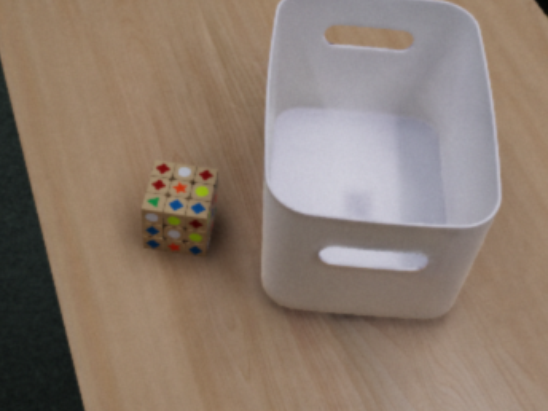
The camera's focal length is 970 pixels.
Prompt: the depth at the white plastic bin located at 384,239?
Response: About 724 millimeters.

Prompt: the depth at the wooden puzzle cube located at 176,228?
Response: About 832 millimeters.

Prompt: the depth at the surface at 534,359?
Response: About 818 millimeters.

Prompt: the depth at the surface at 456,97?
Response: About 909 millimeters.

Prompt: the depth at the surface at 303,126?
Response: About 959 millimeters.

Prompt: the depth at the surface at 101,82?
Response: About 987 millimeters.

